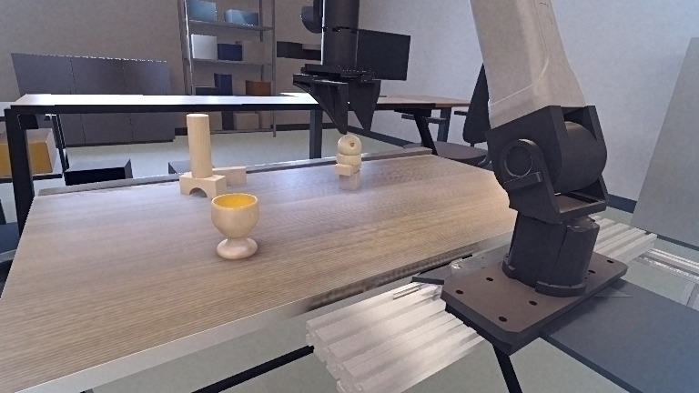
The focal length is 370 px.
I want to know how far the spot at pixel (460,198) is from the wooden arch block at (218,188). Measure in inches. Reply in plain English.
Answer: The distance is about 15.3 inches.
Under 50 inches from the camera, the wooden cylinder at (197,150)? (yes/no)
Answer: Yes.
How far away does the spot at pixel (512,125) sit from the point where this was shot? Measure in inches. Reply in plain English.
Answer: The camera is 12.0 inches from the spot at pixel (512,125).
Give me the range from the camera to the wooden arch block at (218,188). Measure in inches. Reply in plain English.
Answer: Depth: 21.8 inches.
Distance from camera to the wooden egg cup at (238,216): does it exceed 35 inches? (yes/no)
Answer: No.
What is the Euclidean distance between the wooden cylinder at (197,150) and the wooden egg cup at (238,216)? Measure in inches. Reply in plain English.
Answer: Roughly 8.6 inches in a straight line.
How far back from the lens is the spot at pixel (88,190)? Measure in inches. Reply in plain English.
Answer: Its depth is about 22.0 inches.
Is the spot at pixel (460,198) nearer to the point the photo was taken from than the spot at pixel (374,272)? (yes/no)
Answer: No.
